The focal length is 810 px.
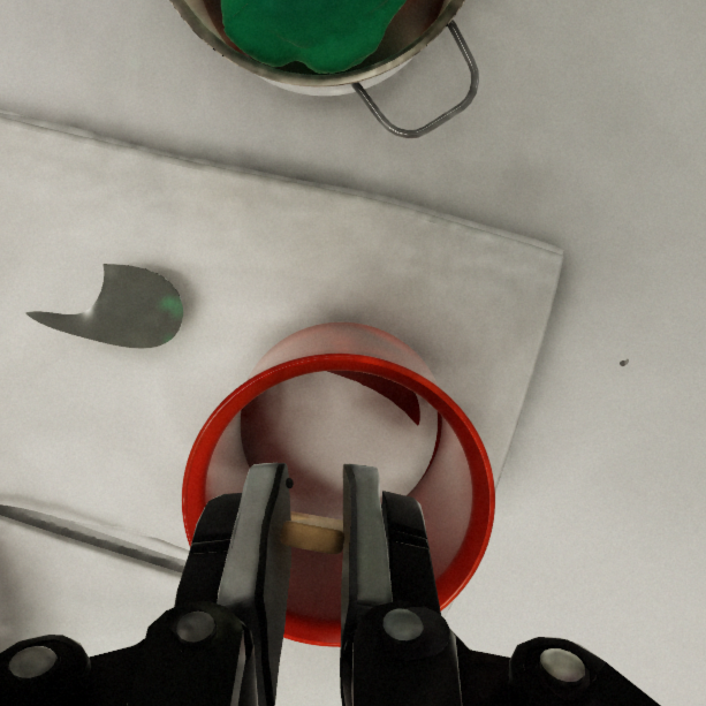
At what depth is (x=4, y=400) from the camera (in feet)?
1.003

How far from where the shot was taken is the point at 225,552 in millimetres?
120

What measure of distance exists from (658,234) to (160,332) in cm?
18.6

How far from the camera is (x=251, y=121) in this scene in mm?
289

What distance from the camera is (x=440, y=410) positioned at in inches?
9.00

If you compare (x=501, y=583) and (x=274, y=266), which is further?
(x=501, y=583)

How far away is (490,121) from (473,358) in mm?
86

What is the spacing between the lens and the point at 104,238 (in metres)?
0.289

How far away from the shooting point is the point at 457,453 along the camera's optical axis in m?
0.265

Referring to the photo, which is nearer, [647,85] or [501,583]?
[647,85]

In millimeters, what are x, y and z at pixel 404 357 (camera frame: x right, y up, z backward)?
(17, -2, -269)

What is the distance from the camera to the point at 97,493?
12.32 inches

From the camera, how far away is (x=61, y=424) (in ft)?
1.006

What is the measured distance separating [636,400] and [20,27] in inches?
10.38

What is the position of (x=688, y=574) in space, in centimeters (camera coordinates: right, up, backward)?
(13.7, -9.1, -33.0)

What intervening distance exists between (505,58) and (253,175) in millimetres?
98

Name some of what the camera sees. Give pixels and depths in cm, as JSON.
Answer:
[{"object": "wooden utensil", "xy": [306, 531], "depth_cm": 12.5}]
